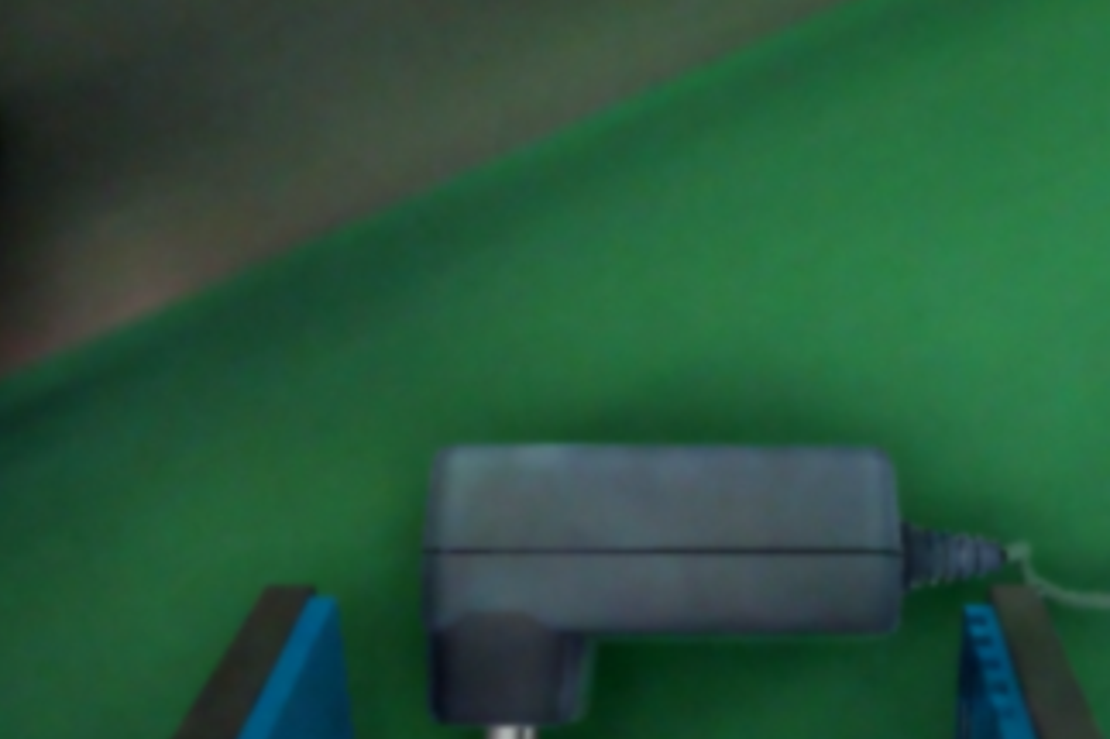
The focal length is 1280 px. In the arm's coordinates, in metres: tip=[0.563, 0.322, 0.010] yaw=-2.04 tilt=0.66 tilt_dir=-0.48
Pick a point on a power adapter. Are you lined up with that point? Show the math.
Power adapter: pixel (778, 555)
Going straight down, the gripper lands at: (663, 666)
Gap right in the picture ≈ 0.016 m
Gap up in the picture ≈ 0.014 m
Picture right, in the arm's axes = (cos(yaw), sin(yaw)) = (cos(-2.04), sin(-2.04)) = (-0.452, -0.892)
Picture up, in the arm's axes = (-sin(yaw), cos(yaw)) = (0.892, -0.452)
Move = gap right · picture right + gap up · picture up = 0.016 · (-0.452, -0.892) + 0.014 · (0.892, -0.452) = (0.005, -0.021) m
Target = tip + move = (0.563, 0.322) + (0.005, -0.021) = (0.568, 0.301) m
Distance to move = √(0.005² + (-0.021)²) = 0.022 m
Lined up (within 0.02 m)? 0.022 ≥ 0.02, so no
